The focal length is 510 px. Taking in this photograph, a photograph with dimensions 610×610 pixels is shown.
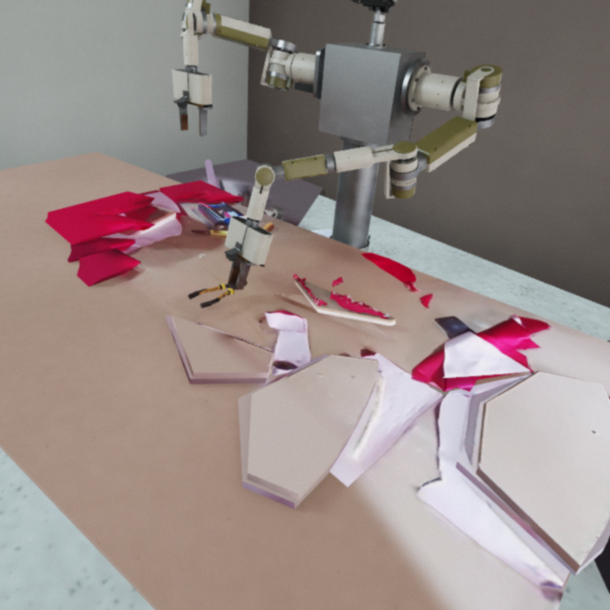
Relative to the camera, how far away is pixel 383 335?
130.3cm

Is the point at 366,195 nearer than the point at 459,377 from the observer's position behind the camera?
No

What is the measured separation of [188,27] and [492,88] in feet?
2.88

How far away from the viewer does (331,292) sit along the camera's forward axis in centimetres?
139.7

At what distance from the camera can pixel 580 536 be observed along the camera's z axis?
81.8cm

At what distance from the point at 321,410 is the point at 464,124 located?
0.94 metres

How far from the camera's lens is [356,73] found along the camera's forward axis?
1.59 metres

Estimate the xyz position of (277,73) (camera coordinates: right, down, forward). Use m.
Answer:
(-0.098, -0.823, 1.810)

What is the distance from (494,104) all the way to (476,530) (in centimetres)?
114.2

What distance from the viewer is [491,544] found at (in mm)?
829

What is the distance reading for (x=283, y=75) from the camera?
181.4cm

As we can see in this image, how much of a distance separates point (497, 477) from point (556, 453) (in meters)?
0.15

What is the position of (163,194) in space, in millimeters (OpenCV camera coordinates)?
(-583, -455, 2072)

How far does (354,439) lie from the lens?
100.1 centimetres

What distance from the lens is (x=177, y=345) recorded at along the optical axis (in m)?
1.19

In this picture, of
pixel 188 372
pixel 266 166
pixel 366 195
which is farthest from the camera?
pixel 366 195

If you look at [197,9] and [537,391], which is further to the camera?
[197,9]
